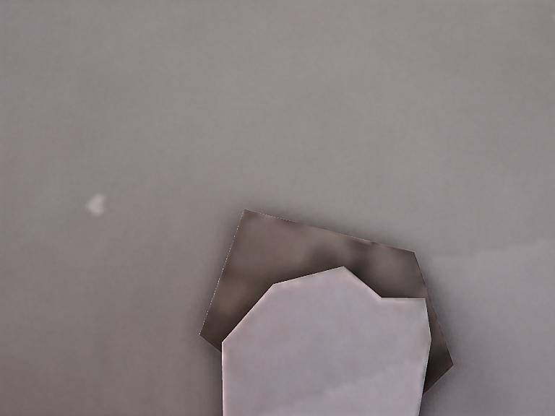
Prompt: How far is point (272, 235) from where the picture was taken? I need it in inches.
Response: 4.1 inches

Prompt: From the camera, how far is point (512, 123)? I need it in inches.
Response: 4.5 inches

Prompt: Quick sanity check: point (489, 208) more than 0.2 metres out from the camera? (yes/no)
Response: no

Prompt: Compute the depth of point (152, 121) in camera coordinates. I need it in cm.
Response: 11.9 centimetres

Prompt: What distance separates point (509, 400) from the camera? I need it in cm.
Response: 10.2 centimetres

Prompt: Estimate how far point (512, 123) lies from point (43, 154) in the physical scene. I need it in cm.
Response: 9.7 centimetres

